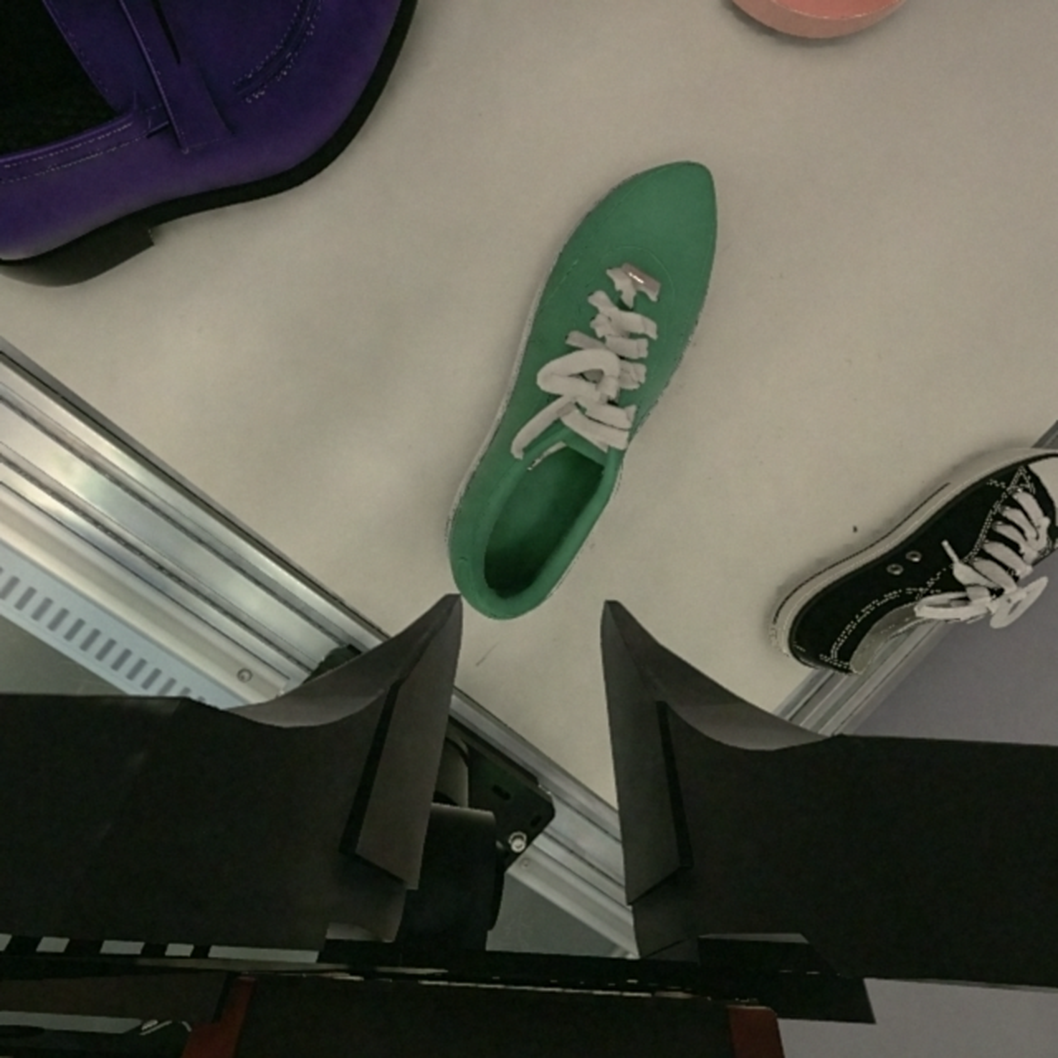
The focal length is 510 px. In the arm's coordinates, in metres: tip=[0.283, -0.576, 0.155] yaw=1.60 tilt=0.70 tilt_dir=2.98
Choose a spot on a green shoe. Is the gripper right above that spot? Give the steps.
Green shoe: at (554, 379)
Where the gripper would land: (494, 505)
Gap right in the picture ≈ 0.022 m
Gap up in the picture ≈ 0.069 m
Picture right, in the arm's axes = (cos(yaw), sin(yaw)) = (cos(1.60), sin(1.60)) = (-0.029, 1.000)
Picture up, in the arm's axes = (-sin(yaw), cos(yaw)) = (-1.000, -0.029)
Move = gap right * picture right + gap up * picture up = 0.022 * (-0.029, 1.000) + 0.069 * (-1.000, -0.029) = (-0.070, 0.020) m
Goal = tip + move = (0.283, -0.576) + (-0.070, 0.020) = (0.213, -0.556) m
Distance to move = sqrt((-0.070)^2 + 0.020^2) = 0.073 m
Lined up (within 0.02 m)? 0.073 >= 0.02, so no
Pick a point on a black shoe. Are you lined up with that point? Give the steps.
Black shoe: at (994, 496)
Where the gripper would land: (494, 505)
Gap right in the picture ≈ 0.345 m
Gap up in the picture ≈ 0.011 m
Picture right, in the arm's axes = (cos(yaw), sin(yaw)) = (cos(1.60), sin(1.60)) = (-0.029, 1.000)
Picture up, in the arm's axes = (-sin(yaw), cos(yaw)) = (-1.000, -0.029)
Move = gap right * picture right + gap up * picture up = 0.345 * (-0.029, 1.000) + 0.011 * (-1.000, -0.029) = (-0.021, 0.345) m
Goal = tip + move = (0.283, -0.576) + (-0.021, 0.345) = (0.262, -0.231) m
Distance to move = sqrt((-0.021)^2 + 0.345^2) = 0.346 m
Lined up (within 0.02 m)? 0.346 >= 0.02, so no
